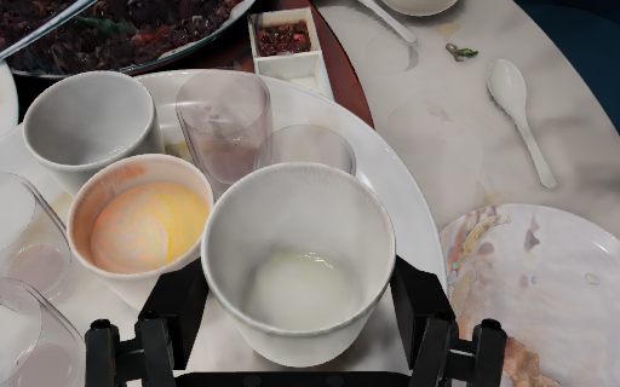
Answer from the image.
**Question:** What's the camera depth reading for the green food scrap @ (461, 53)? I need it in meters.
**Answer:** 0.605

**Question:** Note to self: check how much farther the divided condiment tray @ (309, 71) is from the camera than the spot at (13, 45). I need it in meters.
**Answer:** 0.092

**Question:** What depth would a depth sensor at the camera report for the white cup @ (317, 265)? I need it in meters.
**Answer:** 0.253

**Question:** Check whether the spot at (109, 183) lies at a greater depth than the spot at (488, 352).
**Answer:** Yes

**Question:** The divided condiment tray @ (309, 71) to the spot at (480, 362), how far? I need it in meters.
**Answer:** 0.422

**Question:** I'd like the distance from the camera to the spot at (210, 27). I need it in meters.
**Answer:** 0.503

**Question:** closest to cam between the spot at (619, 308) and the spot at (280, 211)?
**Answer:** spot at (280, 211)

